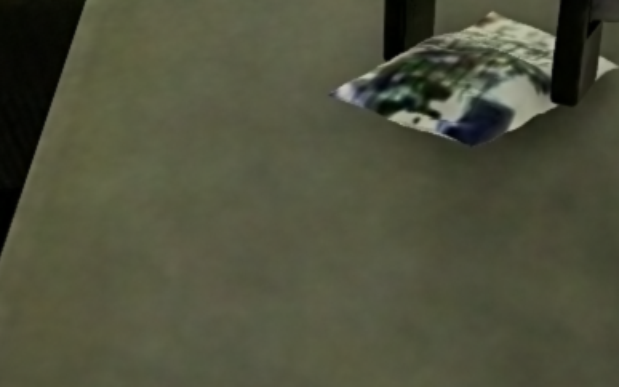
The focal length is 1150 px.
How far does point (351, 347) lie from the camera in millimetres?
290

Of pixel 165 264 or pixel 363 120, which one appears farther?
pixel 363 120

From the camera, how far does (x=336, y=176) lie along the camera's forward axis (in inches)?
13.23

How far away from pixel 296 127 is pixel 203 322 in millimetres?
79

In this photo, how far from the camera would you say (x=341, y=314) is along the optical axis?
298 millimetres

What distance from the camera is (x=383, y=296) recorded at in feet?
0.985

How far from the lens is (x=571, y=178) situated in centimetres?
32.1

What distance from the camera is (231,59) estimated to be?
38.5 centimetres

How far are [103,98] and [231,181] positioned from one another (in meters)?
0.065

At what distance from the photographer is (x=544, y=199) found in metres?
0.317

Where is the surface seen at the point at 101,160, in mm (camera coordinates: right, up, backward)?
(-64, 10, -357)

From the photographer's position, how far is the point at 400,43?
0.333 m

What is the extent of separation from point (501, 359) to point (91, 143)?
0.153m

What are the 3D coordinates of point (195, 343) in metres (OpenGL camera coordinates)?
(-0.029, -0.039, -0.298)

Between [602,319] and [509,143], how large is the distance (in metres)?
0.070

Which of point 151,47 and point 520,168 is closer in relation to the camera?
point 520,168

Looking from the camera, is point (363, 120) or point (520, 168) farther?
point (363, 120)
